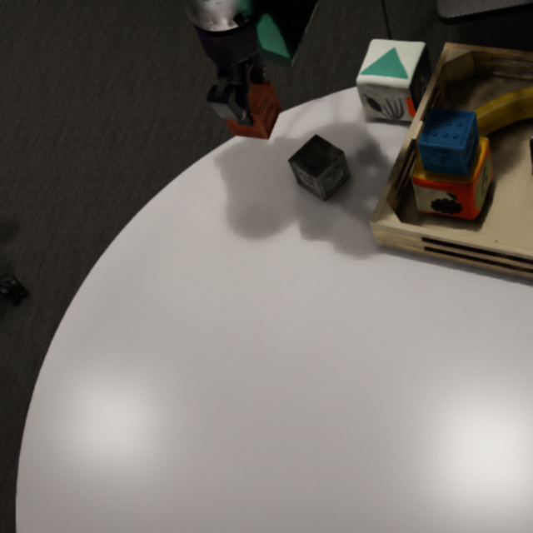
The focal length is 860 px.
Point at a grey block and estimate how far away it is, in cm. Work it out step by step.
Location: (323, 157)
Edges: (300, 147), (340, 187)
Span in pixels = sqrt((340 - 300)**2 + (187 - 147)**2) = 57 px
Actual span ~ 7.6 cm
Distance from the camera = focal length * actual span / span in pixels = 860 * 7.6 / 57 = 114.7 cm
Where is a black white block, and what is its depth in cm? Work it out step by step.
Location: (404, 64)
Edges: (389, 118), (397, 40)
Span in pixels = sqrt((397 - 389)**2 + (118 - 40)**2) = 78 px
Actual span ~ 10.4 cm
Distance from the camera = focal length * actual span / span in pixels = 860 * 10.4 / 78 = 114.7 cm
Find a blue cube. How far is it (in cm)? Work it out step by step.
Location: (458, 136)
Edges: (444, 173), (453, 109)
Span in pixels = sqrt((453 - 444)**2 + (173 - 109)**2) = 65 px
Actual span ~ 7.4 cm
Distance from the camera = focal length * actual span / span in pixels = 860 * 7.4 / 65 = 97.9 cm
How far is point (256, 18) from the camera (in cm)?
94.1
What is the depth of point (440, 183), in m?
1.029
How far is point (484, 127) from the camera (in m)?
1.117
